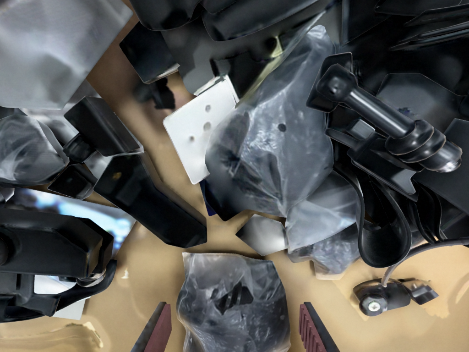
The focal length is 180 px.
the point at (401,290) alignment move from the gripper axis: Right by 14.6 cm and down by 1.6 cm
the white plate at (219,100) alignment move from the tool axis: Left by 1.0 cm and up by 13.8 cm
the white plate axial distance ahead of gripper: 1.0 cm
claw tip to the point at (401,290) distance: 14.9 cm
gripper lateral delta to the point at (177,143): Left by 4.0 cm
